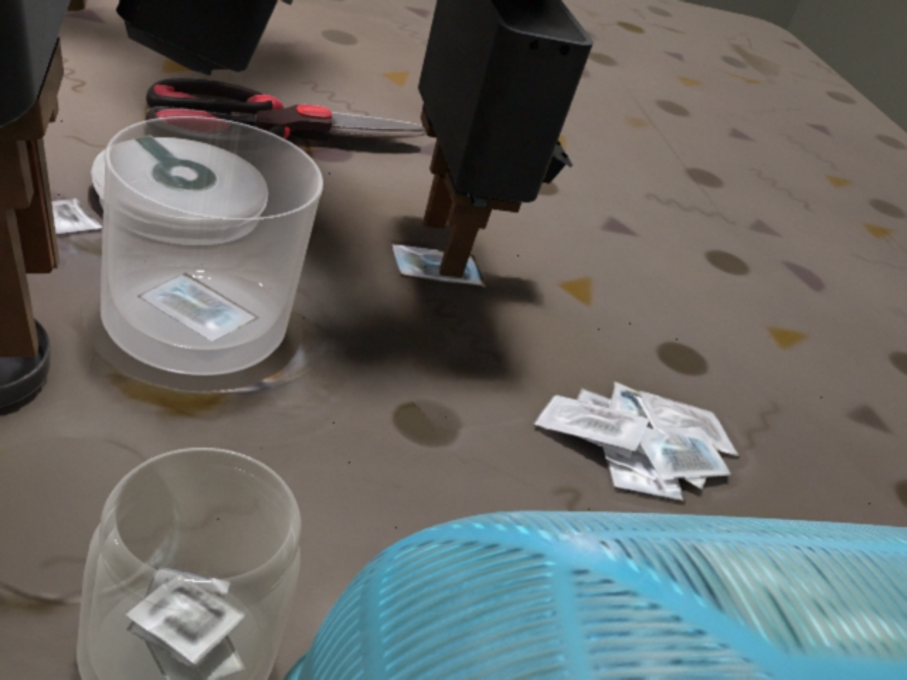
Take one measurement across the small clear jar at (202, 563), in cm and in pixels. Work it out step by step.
True size ≈ 6.7 cm
Opposite edges: (85, 563), (300, 563)
Apparent size = 300 - 85 = 215 px
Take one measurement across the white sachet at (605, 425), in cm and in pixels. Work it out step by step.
True size ≈ 5.3 cm
Opposite edges: (543, 409), (641, 435)
Apparent size = √((641 - 543)² + (435 - 409)²) = 101 px
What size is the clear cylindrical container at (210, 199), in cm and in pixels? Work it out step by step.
True size ≈ 12.9 cm
Opposite edges: (208, 375), (214, 117)
Apparent size = √((214 - 208)² + (375 - 117)²) = 258 px
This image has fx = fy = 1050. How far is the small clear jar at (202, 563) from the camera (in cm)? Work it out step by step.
Depth = focal length × true size / apparent size = 1050 × 6.7 / 215 = 32.7 cm
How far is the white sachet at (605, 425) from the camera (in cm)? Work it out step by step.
Depth = focal length × true size / apparent size = 1050 × 5.3 / 101 = 55.1 cm
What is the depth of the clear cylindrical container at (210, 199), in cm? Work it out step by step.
Depth = focal length × true size / apparent size = 1050 × 12.9 / 258 = 52.5 cm
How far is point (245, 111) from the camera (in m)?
0.720
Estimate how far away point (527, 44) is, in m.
0.487
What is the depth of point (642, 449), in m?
0.532
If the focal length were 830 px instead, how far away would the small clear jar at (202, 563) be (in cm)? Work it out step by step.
Depth = focal length × true size / apparent size = 830 × 6.7 / 215 = 25.9 cm
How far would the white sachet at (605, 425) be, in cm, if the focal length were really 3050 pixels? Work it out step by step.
Depth = focal length × true size / apparent size = 3050 × 5.3 / 101 = 160.0 cm
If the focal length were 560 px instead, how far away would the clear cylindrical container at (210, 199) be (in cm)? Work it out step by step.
Depth = focal length × true size / apparent size = 560 × 12.9 / 258 = 28.0 cm
